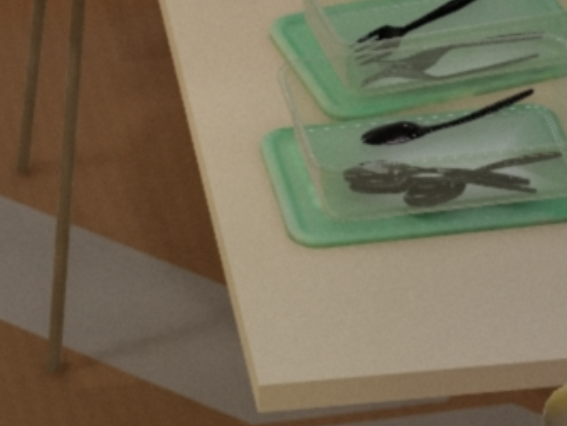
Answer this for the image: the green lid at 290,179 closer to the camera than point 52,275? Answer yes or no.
yes

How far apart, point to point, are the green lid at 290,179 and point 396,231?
0.11 metres

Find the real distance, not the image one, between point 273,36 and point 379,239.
0.28 metres

